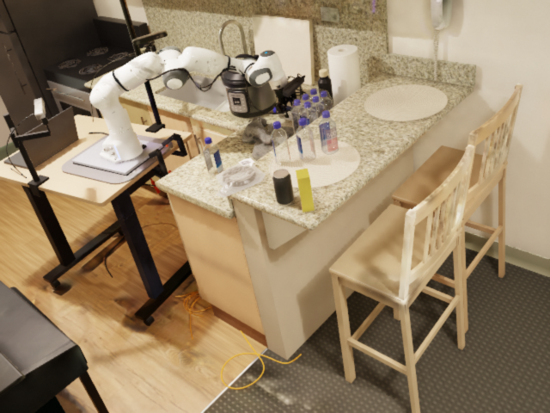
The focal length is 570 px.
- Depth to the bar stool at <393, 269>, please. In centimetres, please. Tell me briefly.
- 213 centimeters.
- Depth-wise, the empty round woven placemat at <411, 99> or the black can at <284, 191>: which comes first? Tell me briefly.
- That's the black can.
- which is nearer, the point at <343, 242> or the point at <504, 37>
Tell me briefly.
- The point at <504, 37> is nearer the lens.
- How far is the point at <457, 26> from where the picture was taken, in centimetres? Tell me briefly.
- About 252 centimeters from the camera.
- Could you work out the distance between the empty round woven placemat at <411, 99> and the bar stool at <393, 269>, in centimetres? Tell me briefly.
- Just about 88 centimeters.
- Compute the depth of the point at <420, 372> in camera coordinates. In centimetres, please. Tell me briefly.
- Roughly 254 centimeters.
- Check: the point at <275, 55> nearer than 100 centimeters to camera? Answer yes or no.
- no
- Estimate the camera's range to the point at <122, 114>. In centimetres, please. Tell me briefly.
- Approximately 263 centimeters.
